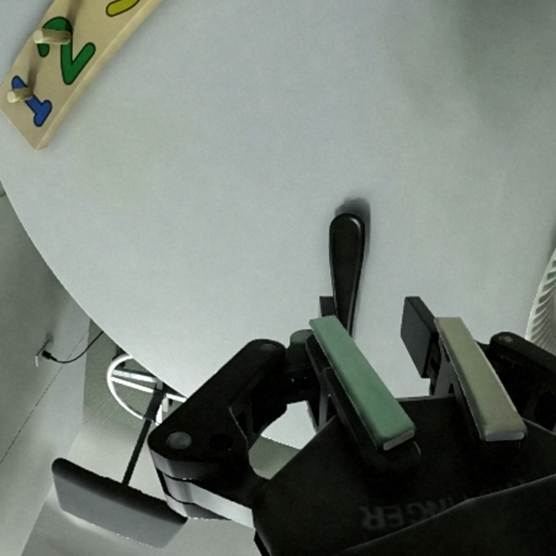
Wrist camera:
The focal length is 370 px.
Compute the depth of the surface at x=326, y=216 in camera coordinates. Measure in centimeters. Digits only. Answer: 20.2
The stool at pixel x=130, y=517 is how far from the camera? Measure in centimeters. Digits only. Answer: 95.3
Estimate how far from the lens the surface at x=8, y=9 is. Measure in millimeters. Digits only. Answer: 141
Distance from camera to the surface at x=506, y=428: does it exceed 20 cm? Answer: Nope
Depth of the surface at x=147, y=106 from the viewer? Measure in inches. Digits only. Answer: 6.9
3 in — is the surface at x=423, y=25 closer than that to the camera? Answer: Nope
